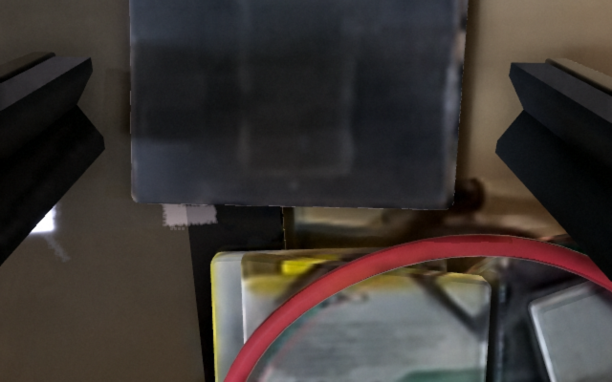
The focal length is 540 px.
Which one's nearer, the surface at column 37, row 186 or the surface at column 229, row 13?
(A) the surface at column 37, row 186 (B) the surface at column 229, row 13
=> A
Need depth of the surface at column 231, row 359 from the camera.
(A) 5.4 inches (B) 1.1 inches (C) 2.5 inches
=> A
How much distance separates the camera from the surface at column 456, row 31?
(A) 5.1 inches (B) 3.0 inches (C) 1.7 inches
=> A
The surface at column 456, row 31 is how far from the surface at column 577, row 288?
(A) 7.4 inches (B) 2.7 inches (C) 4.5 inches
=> B
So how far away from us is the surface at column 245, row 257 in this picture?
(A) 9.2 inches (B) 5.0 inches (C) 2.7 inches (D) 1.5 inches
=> B
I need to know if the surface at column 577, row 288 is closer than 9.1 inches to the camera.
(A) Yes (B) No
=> A
